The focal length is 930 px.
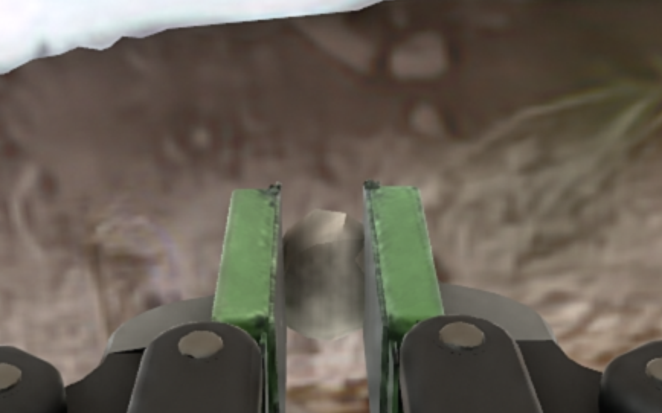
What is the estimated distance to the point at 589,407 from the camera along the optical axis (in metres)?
0.090

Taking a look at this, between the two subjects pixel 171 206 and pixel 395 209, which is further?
pixel 171 206

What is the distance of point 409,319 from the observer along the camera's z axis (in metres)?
0.101

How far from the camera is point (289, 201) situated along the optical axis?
28.6 centimetres

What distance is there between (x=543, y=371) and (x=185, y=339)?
1.43 inches

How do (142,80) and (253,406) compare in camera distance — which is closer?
(253,406)

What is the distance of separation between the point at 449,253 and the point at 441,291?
18.2cm

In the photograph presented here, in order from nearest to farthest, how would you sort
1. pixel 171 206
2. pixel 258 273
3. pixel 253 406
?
pixel 253 406
pixel 258 273
pixel 171 206

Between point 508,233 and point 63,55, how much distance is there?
144 mm

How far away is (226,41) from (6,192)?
3.23 inches

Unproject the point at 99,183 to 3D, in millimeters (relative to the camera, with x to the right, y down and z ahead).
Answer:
(-70, -7, 280)

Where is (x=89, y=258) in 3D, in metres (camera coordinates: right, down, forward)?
(-0.075, 0.016, 0.286)

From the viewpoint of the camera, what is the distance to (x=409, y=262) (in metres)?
0.112

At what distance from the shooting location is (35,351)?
0.962ft

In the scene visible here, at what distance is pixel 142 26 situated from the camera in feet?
0.769

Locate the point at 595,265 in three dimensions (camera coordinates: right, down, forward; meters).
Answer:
(0.082, 0.018, 0.293)

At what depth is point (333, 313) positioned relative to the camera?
0.132m

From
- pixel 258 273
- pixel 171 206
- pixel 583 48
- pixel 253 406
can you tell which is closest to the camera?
pixel 253 406

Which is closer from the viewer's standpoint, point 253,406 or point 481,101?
point 253,406

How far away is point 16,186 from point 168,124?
0.050 m

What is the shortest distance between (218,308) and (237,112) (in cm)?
18.0

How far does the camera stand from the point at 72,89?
0.882 feet

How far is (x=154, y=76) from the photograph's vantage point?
0.891ft
